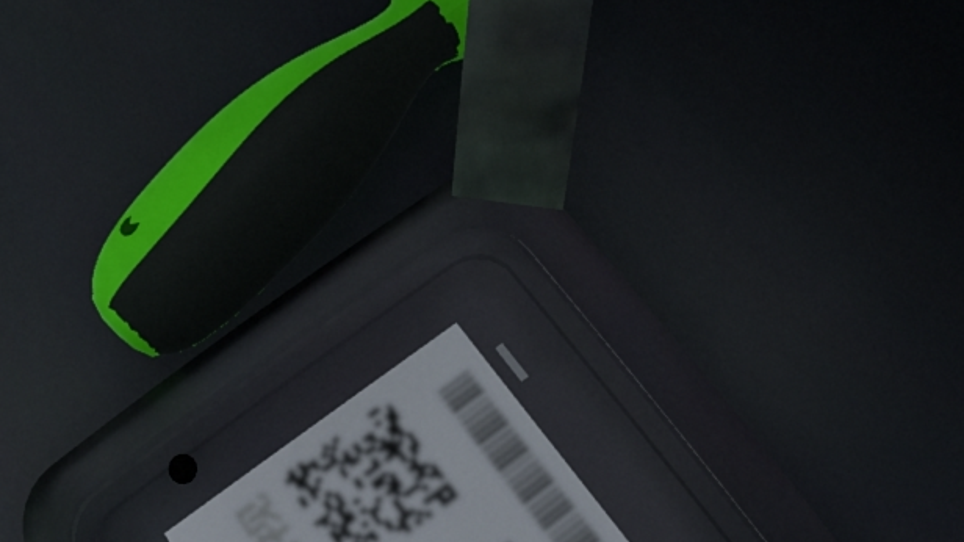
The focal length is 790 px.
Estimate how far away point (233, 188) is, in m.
0.124
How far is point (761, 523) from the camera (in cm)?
10.6
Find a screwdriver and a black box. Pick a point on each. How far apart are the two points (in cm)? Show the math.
Screwdriver: pixel (223, 180), depth ≈ 12.4 cm
Black box: pixel (473, 412), depth ≈ 10.7 cm
Difference in the image plane ≈ 5.5 cm
Depth difference = 12.4 - 10.7 = 1.7 cm
Straight-line distance = sqrt(difference in the image plane^2 + depth difference^2) = sqrt(5.5^2 + 1.7^2) = 5.8 cm
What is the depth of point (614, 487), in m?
0.105
